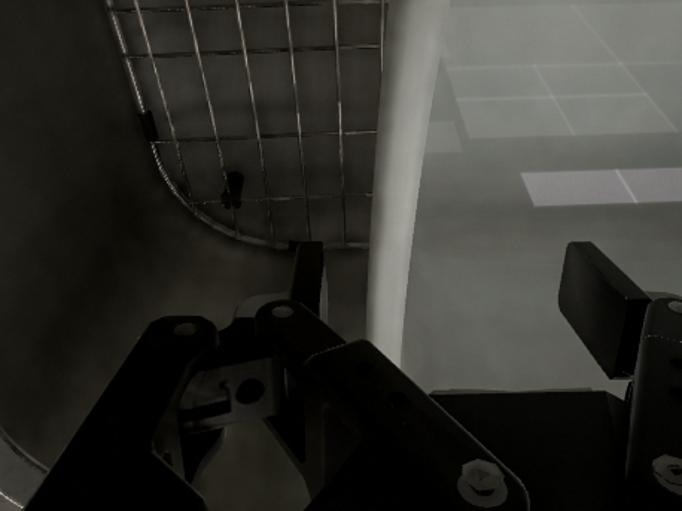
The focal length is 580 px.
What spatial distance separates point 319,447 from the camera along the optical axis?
102 millimetres

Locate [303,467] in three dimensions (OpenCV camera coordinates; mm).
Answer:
(-7, 40, 111)

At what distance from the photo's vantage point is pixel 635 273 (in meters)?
0.42

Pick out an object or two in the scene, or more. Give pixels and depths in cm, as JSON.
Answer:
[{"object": "sink bottom grid", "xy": [227, 197], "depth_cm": 42.1}]

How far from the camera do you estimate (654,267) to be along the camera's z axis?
0.42m

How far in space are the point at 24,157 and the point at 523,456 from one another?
26.7 cm

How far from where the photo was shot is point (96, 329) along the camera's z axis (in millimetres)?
339

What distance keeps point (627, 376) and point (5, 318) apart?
0.25 m

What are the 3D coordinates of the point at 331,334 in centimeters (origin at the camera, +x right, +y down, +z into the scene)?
(-0.2, 1.5, 11.0)

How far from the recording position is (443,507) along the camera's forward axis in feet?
0.23

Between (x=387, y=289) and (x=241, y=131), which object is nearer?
(x=387, y=289)

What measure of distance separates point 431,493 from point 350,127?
14.34 inches

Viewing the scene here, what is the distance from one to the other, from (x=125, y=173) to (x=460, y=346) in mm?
241

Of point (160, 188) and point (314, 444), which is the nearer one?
point (314, 444)

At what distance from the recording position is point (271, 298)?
134mm

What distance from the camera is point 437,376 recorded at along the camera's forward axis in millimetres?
354

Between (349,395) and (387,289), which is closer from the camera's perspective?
(349,395)

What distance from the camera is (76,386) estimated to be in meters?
0.32
